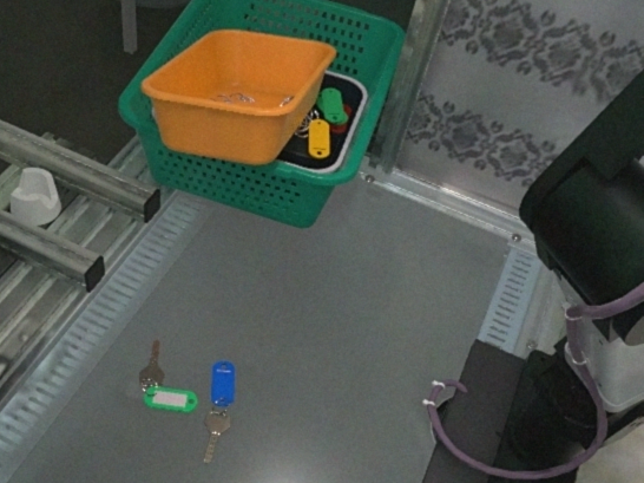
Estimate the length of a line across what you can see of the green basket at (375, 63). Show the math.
Physical size: about 26.0 cm
Edges: (146, 60), (372, 132)
Size in pixels = sqrt((372 - 146)^2 + (132 - 60)^2) = 237 px
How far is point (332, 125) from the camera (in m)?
0.815
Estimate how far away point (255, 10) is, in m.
0.942
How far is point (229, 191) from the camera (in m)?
0.810
